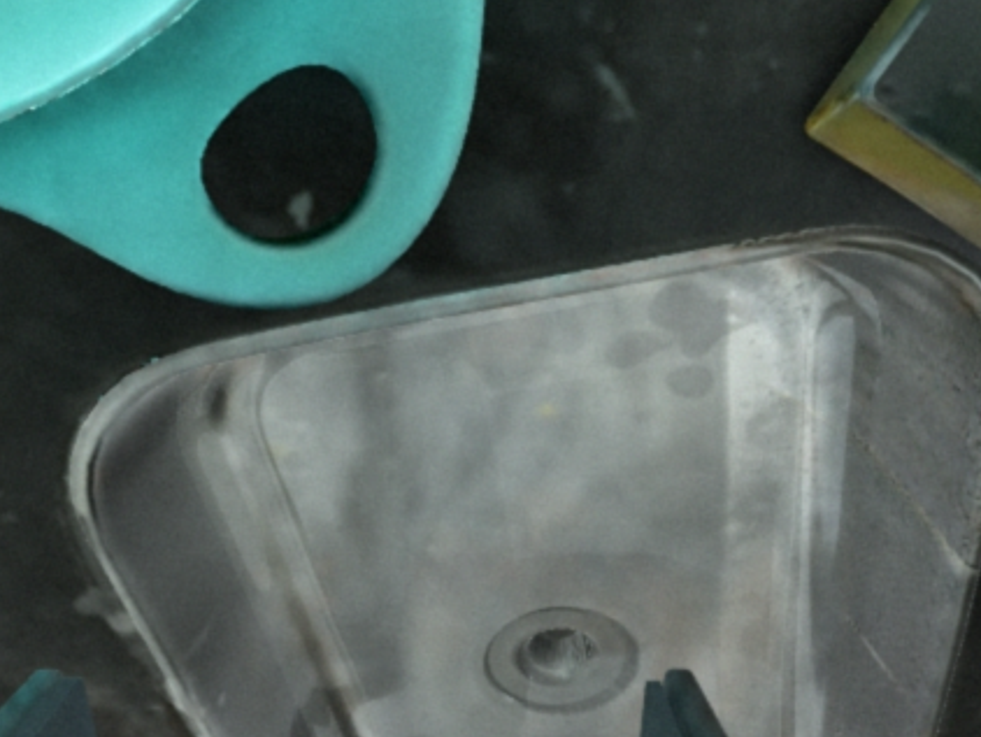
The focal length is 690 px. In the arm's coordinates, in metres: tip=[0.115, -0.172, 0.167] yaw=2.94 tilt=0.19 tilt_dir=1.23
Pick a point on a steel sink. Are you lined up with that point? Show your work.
Steel sink: at (175, 610)
Spot straight below the gripper: (441, 288)
Error right in the picture ≈ -0.117 m
Error up in the picture ≈ -0.136 m
Picture right, in the arm's axes = (cos(yaw), sin(yaw)) = (cos(2.94), sin(2.94)) = (-0.980, 0.200)
Picture up, in the arm's axes = (-sin(yaw), cos(yaw)) = (-0.200, -0.980)
Move = error right × picture right + error up × picture up = -0.117 × (-0.980, 0.200) + (-0.136) × (-0.200, -0.980) = (0.142, 0.110) m
Goal = tip + move = (0.115, -0.172) + (0.142, 0.110) = (0.257, -0.062) m
Distance to move = √(0.142² + 0.110²) = 0.180 m
Lined up (within 0.02 m)? 0.180 ≥ 0.02, so no
